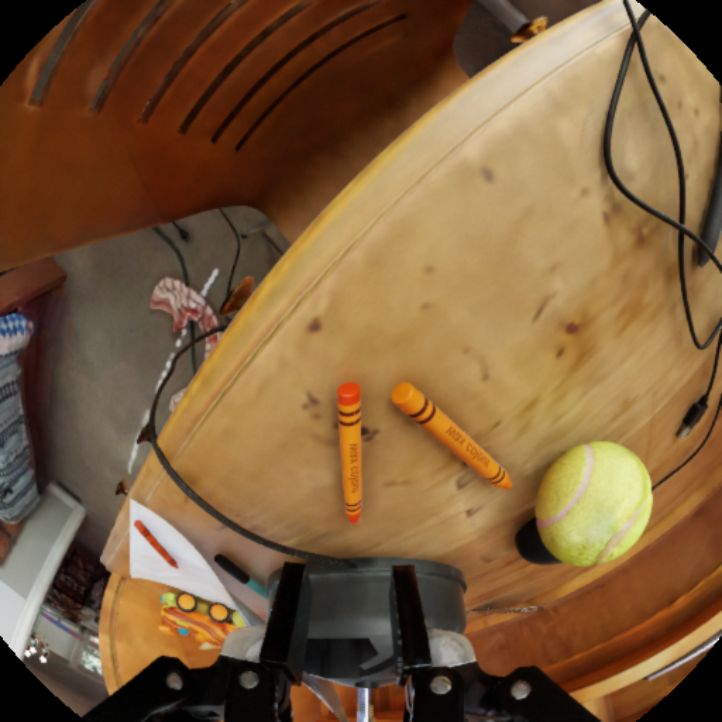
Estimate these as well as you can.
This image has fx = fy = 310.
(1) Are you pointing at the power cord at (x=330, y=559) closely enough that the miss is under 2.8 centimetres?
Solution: no
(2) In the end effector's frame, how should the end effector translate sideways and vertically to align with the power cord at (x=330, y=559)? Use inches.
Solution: left 0.6 inches, down 2.5 inches
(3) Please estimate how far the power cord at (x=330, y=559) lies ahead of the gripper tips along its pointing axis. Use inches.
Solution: around 2.4 inches
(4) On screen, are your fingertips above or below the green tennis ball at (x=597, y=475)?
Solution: below
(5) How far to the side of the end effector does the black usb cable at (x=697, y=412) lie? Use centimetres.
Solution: right 22.4 centimetres
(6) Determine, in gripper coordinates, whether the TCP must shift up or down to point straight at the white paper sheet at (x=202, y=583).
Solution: down
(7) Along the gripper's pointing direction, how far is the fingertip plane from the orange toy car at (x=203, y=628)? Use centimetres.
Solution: around 8.9 centimetres
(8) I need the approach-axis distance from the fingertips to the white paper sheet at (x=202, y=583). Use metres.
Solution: around 0.105 metres
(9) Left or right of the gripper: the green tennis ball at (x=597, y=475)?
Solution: right
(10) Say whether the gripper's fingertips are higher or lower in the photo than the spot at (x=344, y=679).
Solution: higher
